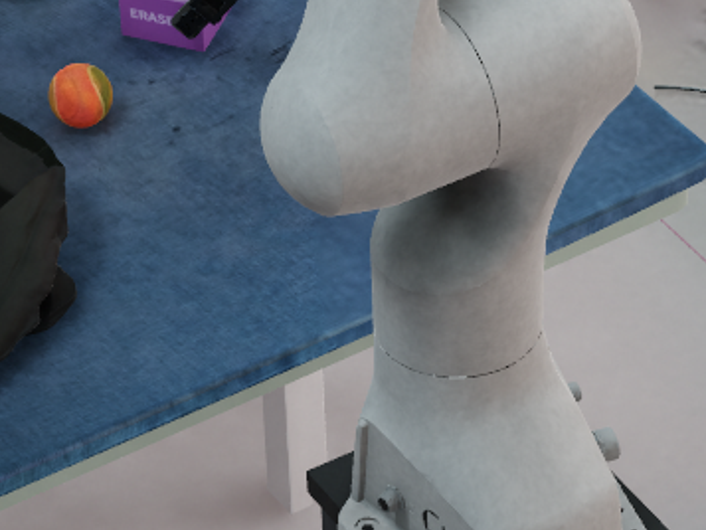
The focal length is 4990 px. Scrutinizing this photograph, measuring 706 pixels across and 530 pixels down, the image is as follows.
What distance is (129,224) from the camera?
3565 millimetres

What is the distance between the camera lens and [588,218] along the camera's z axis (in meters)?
3.557

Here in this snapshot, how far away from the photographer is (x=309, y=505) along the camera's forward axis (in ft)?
14.406

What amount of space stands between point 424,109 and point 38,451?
477mm

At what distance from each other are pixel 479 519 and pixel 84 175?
0.544 m

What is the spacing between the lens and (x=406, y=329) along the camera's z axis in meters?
3.184

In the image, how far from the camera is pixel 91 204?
3584mm

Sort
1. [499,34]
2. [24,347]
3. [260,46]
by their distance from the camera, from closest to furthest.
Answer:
1. [499,34]
2. [24,347]
3. [260,46]

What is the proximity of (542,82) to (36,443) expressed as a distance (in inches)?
20.06

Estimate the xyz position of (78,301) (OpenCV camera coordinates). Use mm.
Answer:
(-193, 26, 3502)

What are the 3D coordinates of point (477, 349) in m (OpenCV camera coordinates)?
(0.079, 0.053, 3.182)

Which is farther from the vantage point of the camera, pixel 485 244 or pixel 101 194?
pixel 101 194

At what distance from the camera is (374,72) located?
303.6cm

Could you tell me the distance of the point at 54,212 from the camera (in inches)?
137.19

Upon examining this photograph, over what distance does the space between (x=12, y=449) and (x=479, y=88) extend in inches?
19.84

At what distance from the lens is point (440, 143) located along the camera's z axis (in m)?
3.056

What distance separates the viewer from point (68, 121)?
3637 mm

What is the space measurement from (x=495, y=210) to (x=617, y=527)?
0.241m

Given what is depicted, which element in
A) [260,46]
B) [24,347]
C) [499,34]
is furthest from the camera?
[260,46]

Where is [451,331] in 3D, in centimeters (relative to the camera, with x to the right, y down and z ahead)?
(6.3, 4.2, 317.1)

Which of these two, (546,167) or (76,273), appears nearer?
(546,167)

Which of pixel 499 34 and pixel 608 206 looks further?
pixel 608 206

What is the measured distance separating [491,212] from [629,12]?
153 mm
